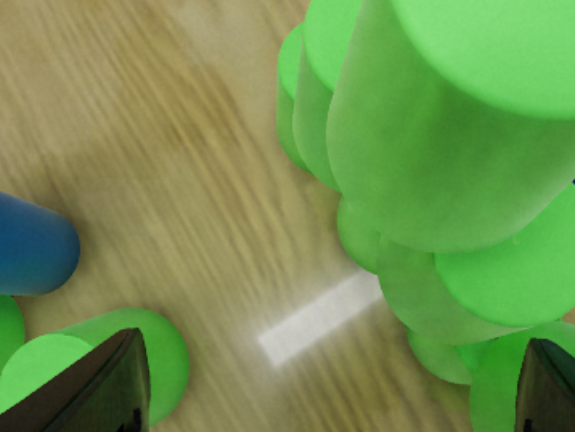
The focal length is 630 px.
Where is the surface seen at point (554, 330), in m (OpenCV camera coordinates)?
(0.092, 0.039, 0.209)

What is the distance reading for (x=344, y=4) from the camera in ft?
0.544

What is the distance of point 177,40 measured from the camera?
351mm

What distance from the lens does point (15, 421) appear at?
2.87 inches

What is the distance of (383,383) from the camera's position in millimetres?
316

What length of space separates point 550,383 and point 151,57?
1.015ft

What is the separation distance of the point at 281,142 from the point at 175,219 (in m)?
0.069

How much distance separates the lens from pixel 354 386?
0.317m

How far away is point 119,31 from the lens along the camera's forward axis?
1.163ft

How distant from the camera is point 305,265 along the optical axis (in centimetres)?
32.7

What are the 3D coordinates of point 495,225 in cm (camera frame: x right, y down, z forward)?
(4.3, 0.2, 12.6)

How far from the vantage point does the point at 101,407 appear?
0.083 metres

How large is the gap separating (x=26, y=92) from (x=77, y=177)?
0.187 feet

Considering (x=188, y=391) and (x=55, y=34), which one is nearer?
(x=188, y=391)

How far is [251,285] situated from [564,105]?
0.267m

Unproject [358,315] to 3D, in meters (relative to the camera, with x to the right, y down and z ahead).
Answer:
(0.037, 0.051, 0.321)

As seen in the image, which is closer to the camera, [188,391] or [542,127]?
[542,127]

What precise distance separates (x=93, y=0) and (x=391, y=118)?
0.309 m

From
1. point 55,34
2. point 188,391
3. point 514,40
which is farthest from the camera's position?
point 55,34

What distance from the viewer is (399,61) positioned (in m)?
0.082

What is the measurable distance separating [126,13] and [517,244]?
278 millimetres

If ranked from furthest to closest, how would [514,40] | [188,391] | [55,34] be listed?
[55,34] > [188,391] > [514,40]
